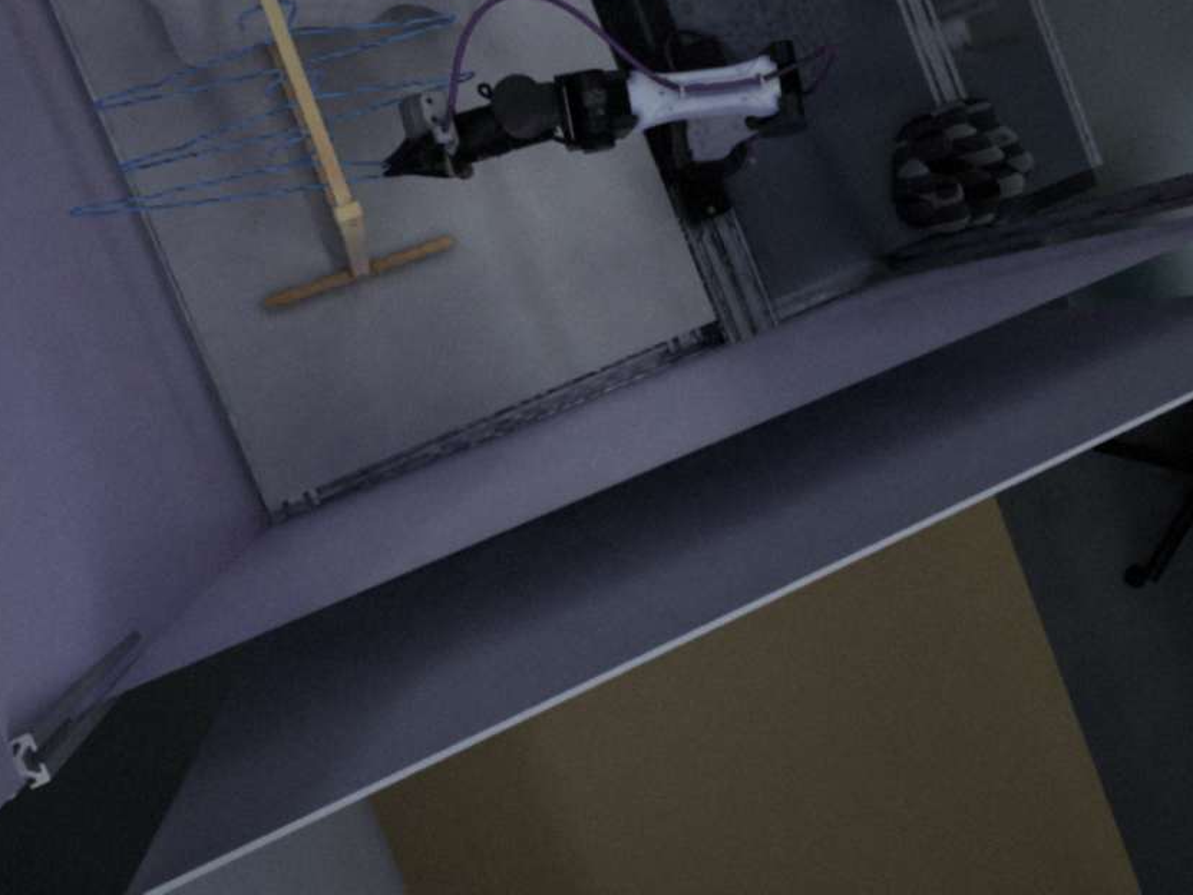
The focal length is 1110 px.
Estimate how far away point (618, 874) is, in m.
1.687
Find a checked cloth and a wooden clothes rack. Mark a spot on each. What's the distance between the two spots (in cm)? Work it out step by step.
Checked cloth: at (945, 177), depth ≈ 174.6 cm
Wooden clothes rack: at (287, 58), depth ≈ 102.6 cm
Offset in the image plane ≈ 78.2 cm
Depth offset = 174.6 - 102.6 = 72.0 cm
Straight-line distance = √(offset in the image plane² + depth offset²) = √(78.2² + 72.0²) = 106.3 cm
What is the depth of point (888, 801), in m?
1.801
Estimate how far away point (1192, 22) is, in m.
2.029
